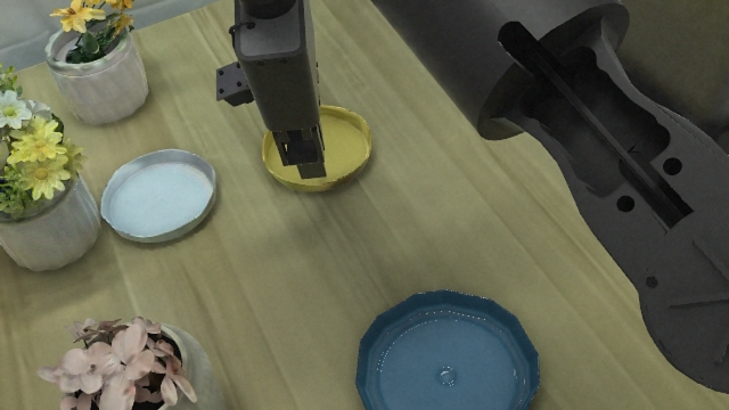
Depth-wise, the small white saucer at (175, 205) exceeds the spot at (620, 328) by 12.4 cm.
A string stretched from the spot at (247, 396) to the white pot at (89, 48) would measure 39.1 cm.
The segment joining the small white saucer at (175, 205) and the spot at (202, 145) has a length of 8.3 cm.
